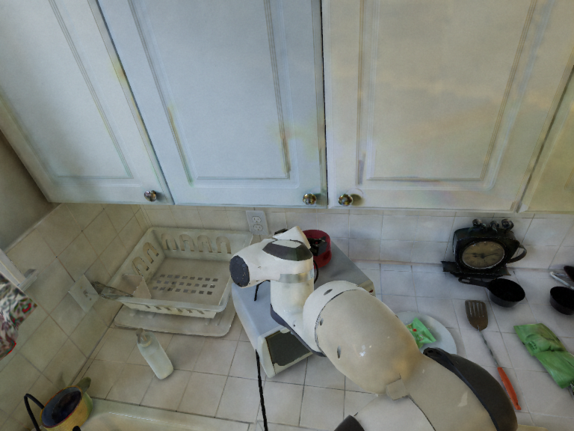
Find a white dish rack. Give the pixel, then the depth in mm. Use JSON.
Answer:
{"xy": [119, 285], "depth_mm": 1150}

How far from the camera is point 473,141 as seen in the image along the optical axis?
605mm

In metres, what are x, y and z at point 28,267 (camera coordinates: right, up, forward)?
(-0.664, -0.134, 0.863)

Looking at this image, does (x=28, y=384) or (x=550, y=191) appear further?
(x=28, y=384)

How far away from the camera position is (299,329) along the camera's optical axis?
61.7cm

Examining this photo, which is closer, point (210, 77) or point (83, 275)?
point (210, 77)

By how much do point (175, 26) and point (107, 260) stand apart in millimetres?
848

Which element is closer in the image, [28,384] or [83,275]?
[28,384]

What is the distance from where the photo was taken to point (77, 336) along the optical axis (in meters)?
1.02

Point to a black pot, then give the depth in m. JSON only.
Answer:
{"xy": [501, 289], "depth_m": 1.101}

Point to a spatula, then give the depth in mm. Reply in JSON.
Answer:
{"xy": [481, 321], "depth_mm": 1016}

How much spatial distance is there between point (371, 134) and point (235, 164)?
28.9cm

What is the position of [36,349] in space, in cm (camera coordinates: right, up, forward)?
(-66.5, -35.6, 89.1)

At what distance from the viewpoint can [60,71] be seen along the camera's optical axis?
2.167 ft

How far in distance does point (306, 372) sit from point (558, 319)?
2.530 ft

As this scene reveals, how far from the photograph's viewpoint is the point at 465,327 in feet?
3.34

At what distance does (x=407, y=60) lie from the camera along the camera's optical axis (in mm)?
543

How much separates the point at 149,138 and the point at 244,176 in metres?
0.22

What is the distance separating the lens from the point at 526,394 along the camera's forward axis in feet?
2.80

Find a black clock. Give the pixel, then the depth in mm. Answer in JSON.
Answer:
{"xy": [473, 256], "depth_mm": 1088}

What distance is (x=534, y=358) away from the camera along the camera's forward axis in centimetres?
92.4
